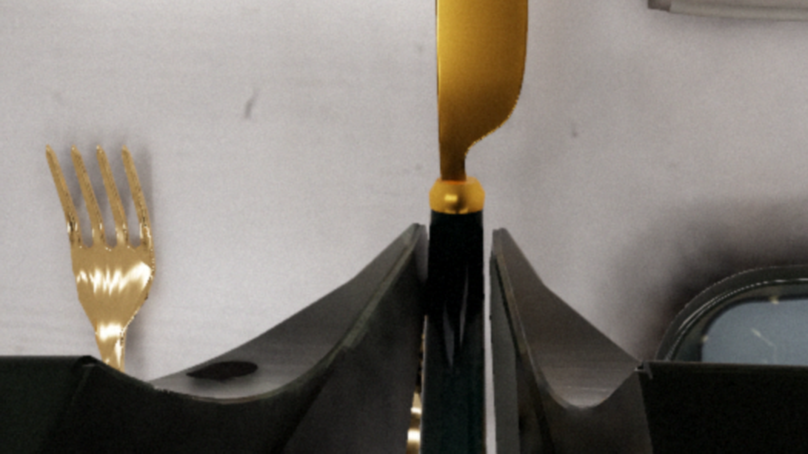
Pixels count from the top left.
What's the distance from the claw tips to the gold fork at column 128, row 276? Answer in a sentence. I'd put it at 0.127 m.
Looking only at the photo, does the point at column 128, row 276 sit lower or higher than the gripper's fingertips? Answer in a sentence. The point at column 128, row 276 is lower in the photo.
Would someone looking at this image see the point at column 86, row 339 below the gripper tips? Yes.
